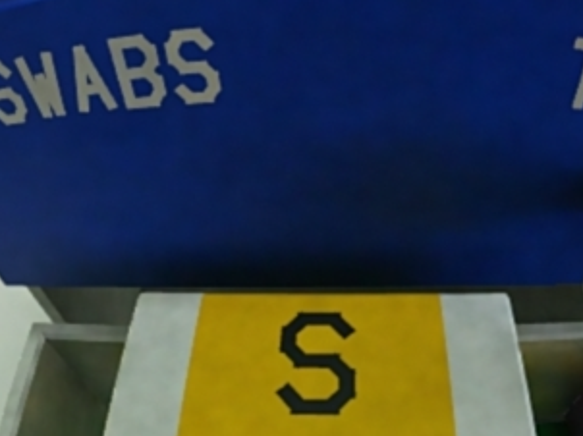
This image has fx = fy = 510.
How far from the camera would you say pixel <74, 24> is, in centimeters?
about 6.2 cm
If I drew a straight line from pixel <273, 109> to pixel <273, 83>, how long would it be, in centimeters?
about 0.4 cm
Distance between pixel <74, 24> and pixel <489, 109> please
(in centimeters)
about 6.0 cm
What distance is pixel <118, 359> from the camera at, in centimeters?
about 11.5 cm
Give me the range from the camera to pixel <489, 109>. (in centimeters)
about 6.8 cm
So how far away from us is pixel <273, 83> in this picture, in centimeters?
about 6.8 cm
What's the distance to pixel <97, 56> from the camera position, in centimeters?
about 6.6 cm
